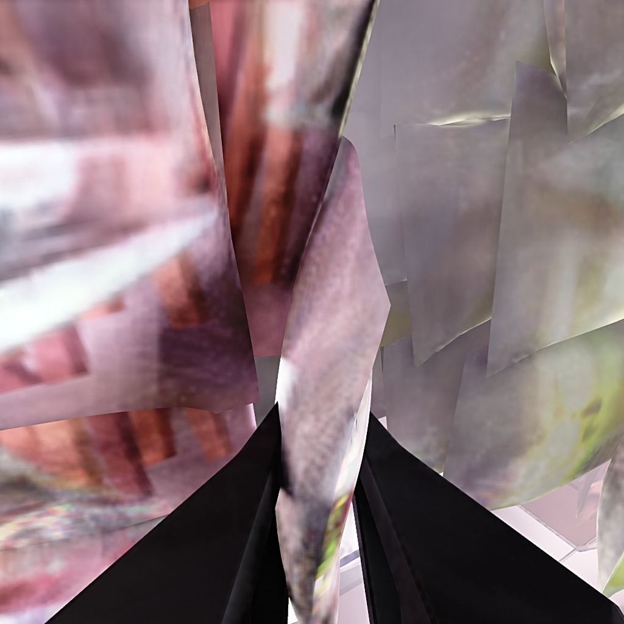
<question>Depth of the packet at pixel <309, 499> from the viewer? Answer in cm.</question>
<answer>~6.7 centimeters</answer>
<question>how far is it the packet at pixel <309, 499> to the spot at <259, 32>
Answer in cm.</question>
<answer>~9.2 centimeters</answer>
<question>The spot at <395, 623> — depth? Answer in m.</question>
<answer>~0.082 meters</answer>
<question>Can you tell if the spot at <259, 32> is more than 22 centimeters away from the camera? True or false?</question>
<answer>False</answer>
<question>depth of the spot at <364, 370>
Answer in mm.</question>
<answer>~52 millimeters</answer>
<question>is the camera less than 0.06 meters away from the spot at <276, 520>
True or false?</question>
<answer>False</answer>
